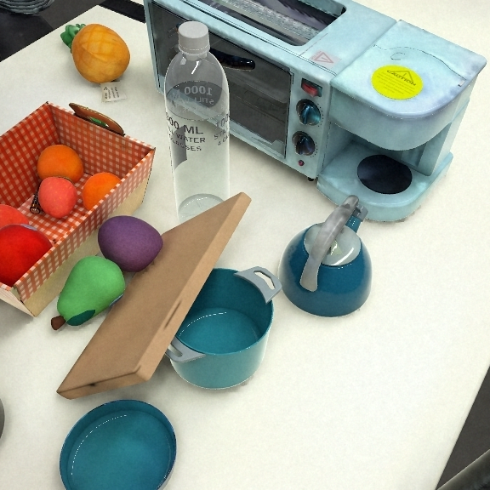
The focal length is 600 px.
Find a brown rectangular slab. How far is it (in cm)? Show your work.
Position in the image: (147, 316)
Edge pixels: (97, 393), (226, 199)
Size in pixels = sqrt((226 - 97)^2 + (393 - 199)^2) = 233 px
Physical size ≈ 25.9 cm
Distance = focal length * physical size / size in pixels = 600 * 25.9 / 233 = 66.7 cm
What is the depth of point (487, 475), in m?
0.447
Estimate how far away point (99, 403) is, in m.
0.668
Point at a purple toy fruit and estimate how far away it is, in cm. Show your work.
Position in the image: (128, 253)
Edge pixels: (103, 222), (153, 260)
Size in pixels = sqrt((153 - 103)^2 + (260 - 222)^2) = 63 px
Physical size ≈ 7.6 cm
Distance = focal length * physical size / size in pixels = 600 * 7.6 / 63 = 72.4 cm
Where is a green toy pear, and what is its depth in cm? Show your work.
Position in the image: (78, 296)
Edge pixels: (57, 307), (119, 268)
Size in pixels = sqrt((119 - 57)^2 + (307 - 268)^2) = 73 px
Physical size ≈ 8.4 cm
Distance = focal length * physical size / size in pixels = 600 * 8.4 / 73 = 69.0 cm
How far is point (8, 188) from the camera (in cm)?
79.4
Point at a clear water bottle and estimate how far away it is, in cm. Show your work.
Position in the image: (191, 133)
Edge pixels: (168, 135), (228, 132)
Size in pixels = sqrt((228 - 168)^2 + (135 - 132)^2) = 60 px
Physical size ≈ 7.1 cm
Distance = focal length * physical size / size in pixels = 600 * 7.1 / 60 = 71.0 cm
